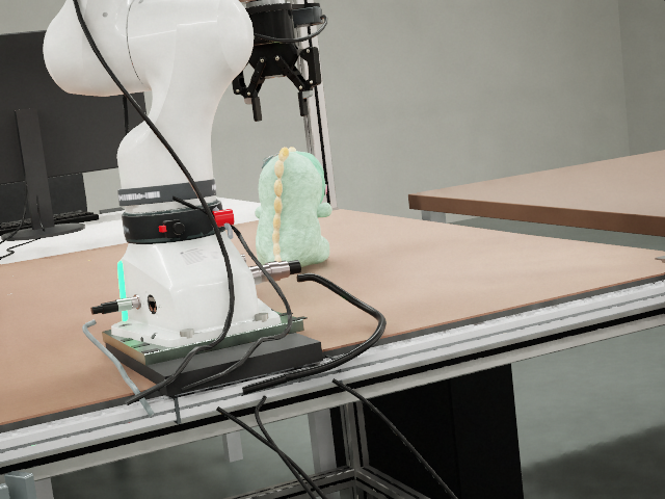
point-to-point distance point x=294, y=423–the green dinosaur plush at x=297, y=182 (metres) = 1.9
the green dinosaur plush at x=297, y=182 vs point x=7, y=57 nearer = green dinosaur plush at x=297, y=182
depth reading for point x=126, y=299 (metres) = 1.4
closest between point x=355, y=335 and point x=294, y=423 = point x=355, y=335
Distance (point x=631, y=454, point x=7, y=57) (metres) = 1.8
relative depth point x=631, y=454 wrt point x=253, y=280 (metres) = 1.7
